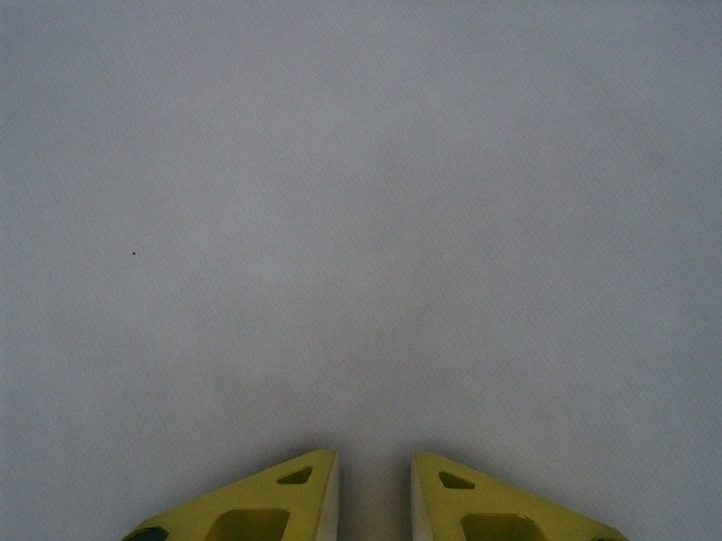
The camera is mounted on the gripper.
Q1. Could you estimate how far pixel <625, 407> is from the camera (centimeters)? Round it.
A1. 9

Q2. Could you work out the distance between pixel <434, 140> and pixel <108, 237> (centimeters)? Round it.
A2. 8

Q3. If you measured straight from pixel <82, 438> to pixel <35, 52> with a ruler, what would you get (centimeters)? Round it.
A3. 9

